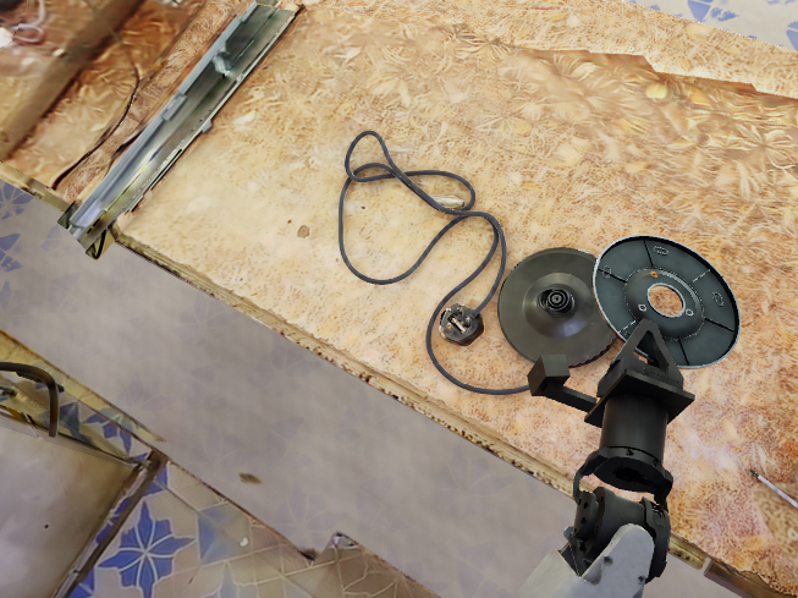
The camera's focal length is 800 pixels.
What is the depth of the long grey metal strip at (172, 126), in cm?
125.6
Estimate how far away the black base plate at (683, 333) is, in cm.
82.5
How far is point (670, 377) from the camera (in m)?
0.744
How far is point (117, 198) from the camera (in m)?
1.206
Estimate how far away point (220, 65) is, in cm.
127.4
